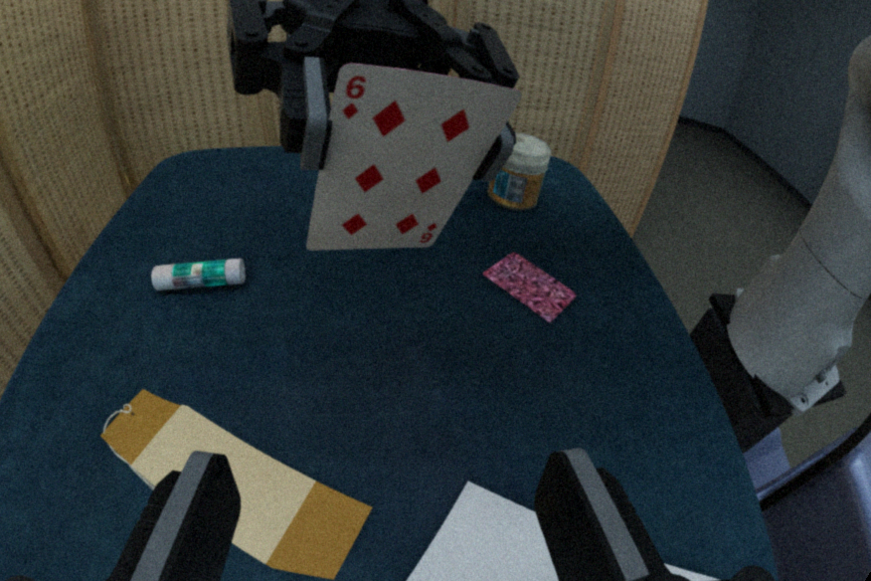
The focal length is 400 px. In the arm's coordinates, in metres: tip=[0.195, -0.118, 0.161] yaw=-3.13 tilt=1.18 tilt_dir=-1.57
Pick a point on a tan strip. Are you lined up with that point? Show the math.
Tan strip: at (313, 535)
Going straight down, the gripper lands at: (380, 558)
Gap right in the image ≈ -0.043 m
Gap up in the image ≈ 0.013 m
Image right, in the arm's axes = (cos(yaw), sin(yaw)) = (cos(-3.13), sin(-3.13)) = (-1.000, -0.012)
Image up, in the arm's axes = (-sin(yaw), cos(yaw)) = (0.012, -1.000)
Move = gap right · image right + gap up · image up = -0.043 · (-1.000, -0.012) + 0.013 · (0.012, -1.000) = (0.043, -0.012) m
Target = tip + move = (0.195, -0.118) + (0.043, -0.012) = (0.238, -0.130) m
Distance to move = √(0.043² + (-0.012)²) = 0.045 m
Lined up (within 0.02 m)? 0.045 ≥ 0.02, so no
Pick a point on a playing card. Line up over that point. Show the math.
Playing card: at (389, 126)
Going straight down, the gripper lands at: (380, 558)
Gap right in the image ≈ 0.001 m
Gap up in the image ≈ 0.084 m
Image right, in the arm's axes = (cos(yaw), sin(yaw)) = (cos(-3.13), sin(-3.13)) = (-1.000, -0.012)
Image up, in the arm's axes = (-sin(yaw), cos(yaw)) = (0.012, -1.000)
Move = gap right · image right + gap up · image up = 0.001 · (-1.000, -0.012) + 0.084 · (0.012, -1.000) = (0.000, -0.084) m
Target = tip + move = (0.195, -0.118) + (0.000, -0.084) = (0.195, -0.202) m
Distance to move = √(0.000² + (-0.084)²) = 0.084 m
Already lined up (within 0.02 m)? 0.084 ≥ 0.02, so no
